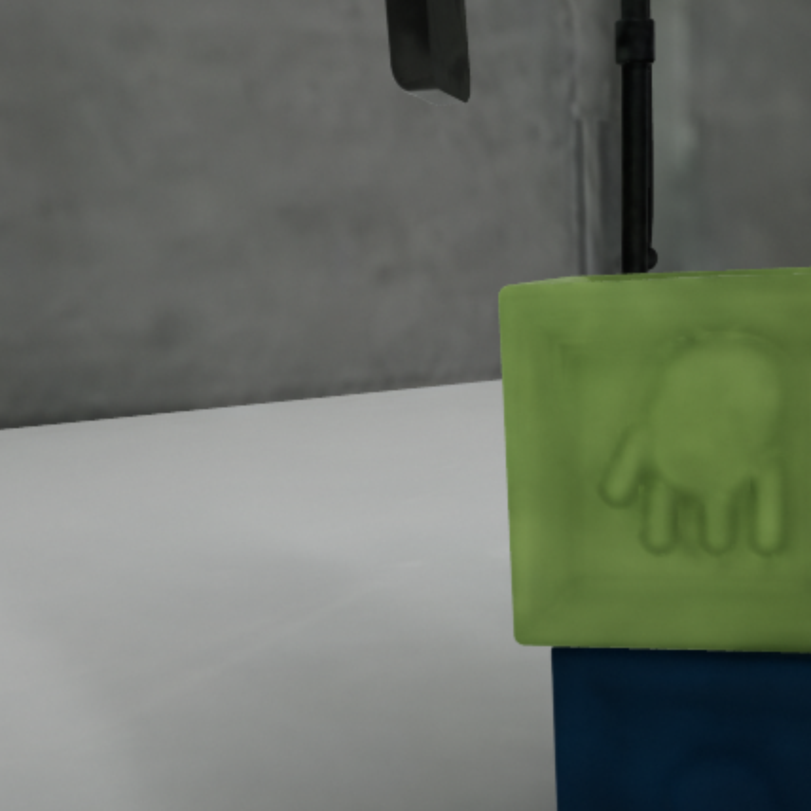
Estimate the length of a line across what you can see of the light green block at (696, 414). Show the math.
True size ≈ 5.4 cm
Edges: (696, 270), (696, 649)
Size in the image = 649 − 270 = 379 px
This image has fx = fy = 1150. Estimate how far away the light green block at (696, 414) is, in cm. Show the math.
Distance = focal length × true size / size in the image = 1150 × 5.4 / 379 = 16.4 cm
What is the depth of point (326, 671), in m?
0.326
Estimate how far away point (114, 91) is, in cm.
89.2
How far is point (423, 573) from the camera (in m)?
0.427
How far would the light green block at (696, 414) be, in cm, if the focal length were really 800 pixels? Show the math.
Distance = focal length × true size / size in the image = 800 × 5.4 / 379 = 11.4 cm
